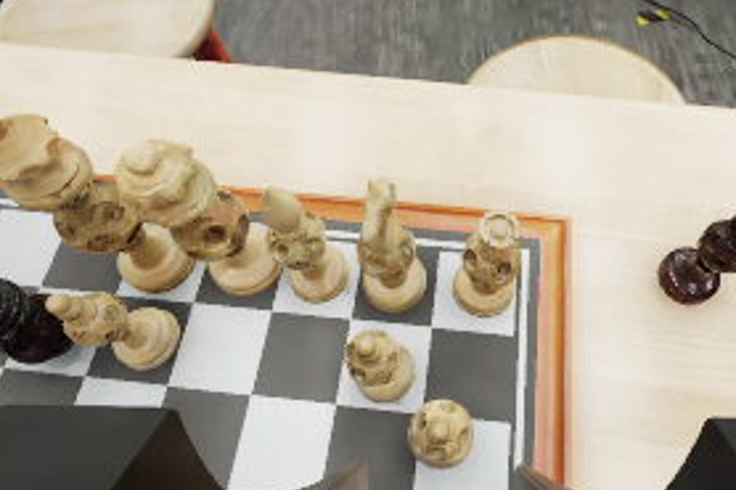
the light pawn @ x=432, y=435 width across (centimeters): 2.3
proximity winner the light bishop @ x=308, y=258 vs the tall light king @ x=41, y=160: tall light king
